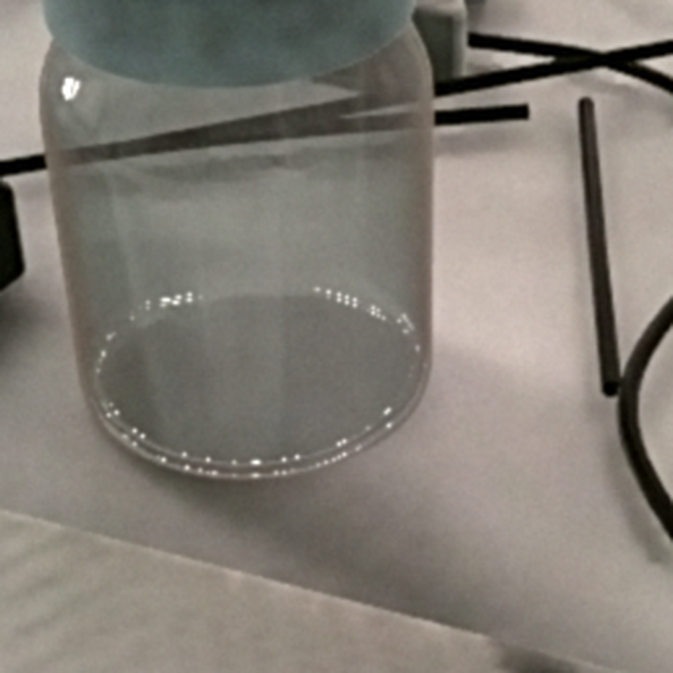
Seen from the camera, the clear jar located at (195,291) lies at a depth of 29 cm.
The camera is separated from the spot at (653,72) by 42 cm.
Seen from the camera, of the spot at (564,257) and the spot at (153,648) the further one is the spot at (564,257).
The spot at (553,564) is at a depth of 29 cm.
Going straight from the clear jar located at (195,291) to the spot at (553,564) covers 8 cm.
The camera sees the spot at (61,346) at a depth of 35 cm.
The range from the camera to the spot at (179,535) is 30 cm.
